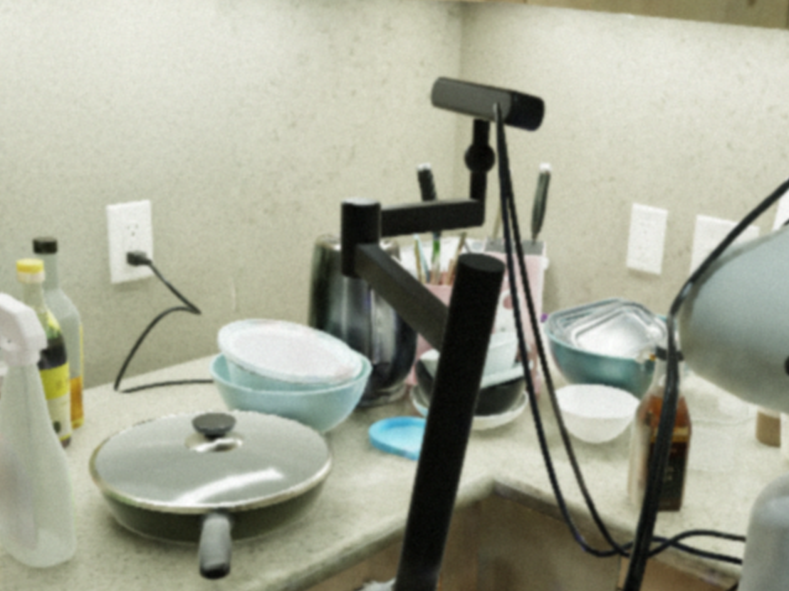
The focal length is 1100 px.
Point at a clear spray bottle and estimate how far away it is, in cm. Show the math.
Pixel: (32, 512)
Edge pixels: (13, 297), (40, 567)
Size in the image = sqrt((40 - 13)^2 + (567 - 297)^2) = 271 px
True size: about 28.5 cm
Distance from the camera = focal length * true size / size in the image = 1100 * 28.5 / 271 = 115.7 cm
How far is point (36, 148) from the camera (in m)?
1.478
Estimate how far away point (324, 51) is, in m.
1.843
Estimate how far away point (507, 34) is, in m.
2.041
